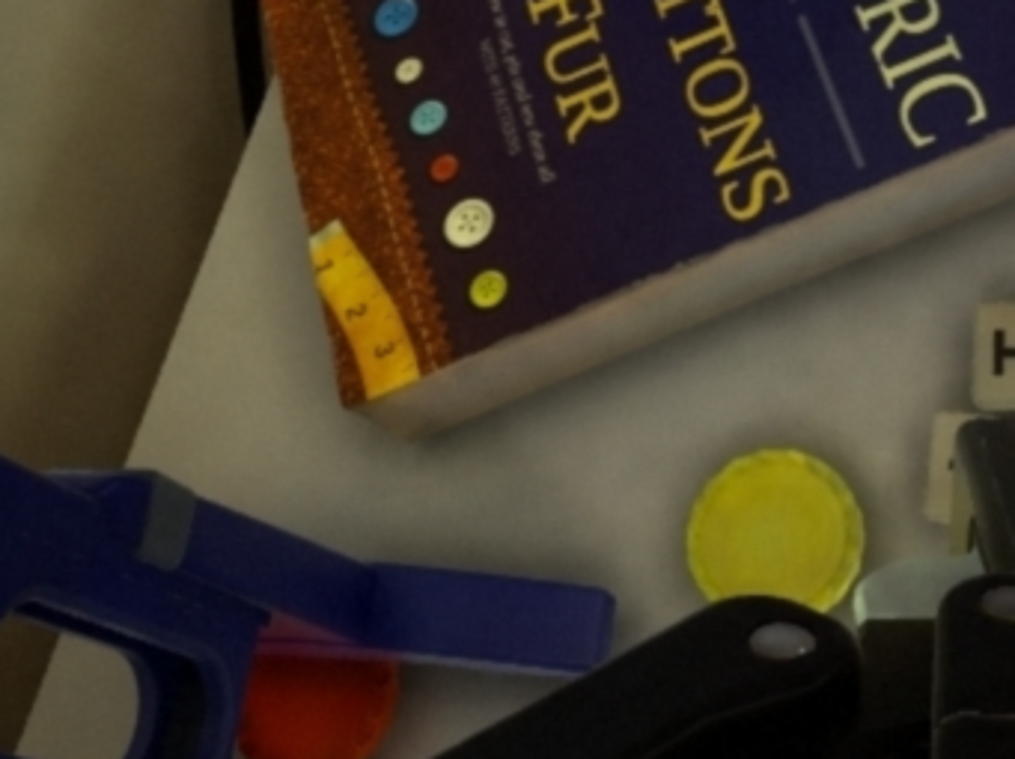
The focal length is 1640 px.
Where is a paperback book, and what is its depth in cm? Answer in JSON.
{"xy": [522, 162], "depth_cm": 31.4}
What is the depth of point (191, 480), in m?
0.34
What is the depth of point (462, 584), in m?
0.29
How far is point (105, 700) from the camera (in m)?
0.32
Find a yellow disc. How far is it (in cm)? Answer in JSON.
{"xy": [781, 552], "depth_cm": 29.2}
